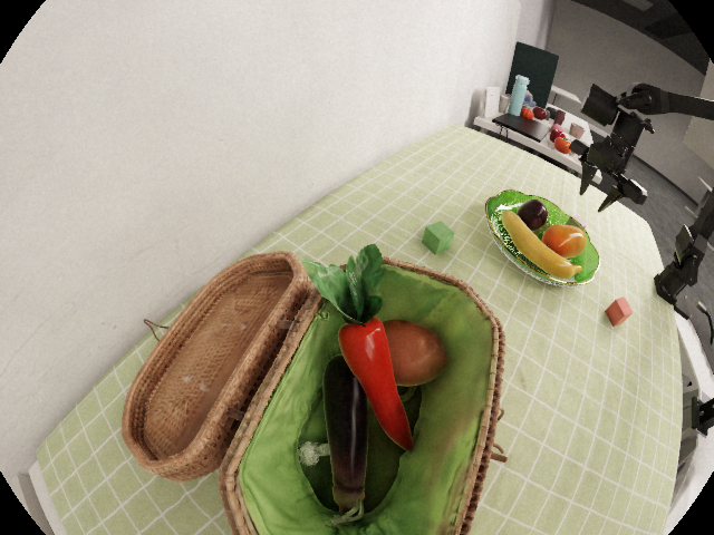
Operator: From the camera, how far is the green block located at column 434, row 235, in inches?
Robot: 16.1
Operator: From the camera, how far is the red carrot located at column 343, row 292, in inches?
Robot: 9.0
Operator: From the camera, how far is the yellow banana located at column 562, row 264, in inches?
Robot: 14.5
